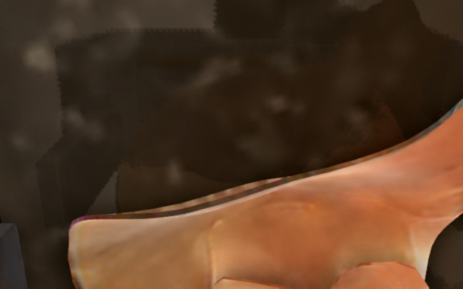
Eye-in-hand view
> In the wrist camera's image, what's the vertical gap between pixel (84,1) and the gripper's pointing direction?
3.9 cm up
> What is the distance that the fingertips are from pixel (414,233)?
2.6 cm
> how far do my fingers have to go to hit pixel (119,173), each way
2.6 cm to the left, 1.0 cm up, 1.2 cm forward
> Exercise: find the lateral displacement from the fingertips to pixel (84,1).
2.9 cm to the left
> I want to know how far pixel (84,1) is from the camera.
6.9 cm
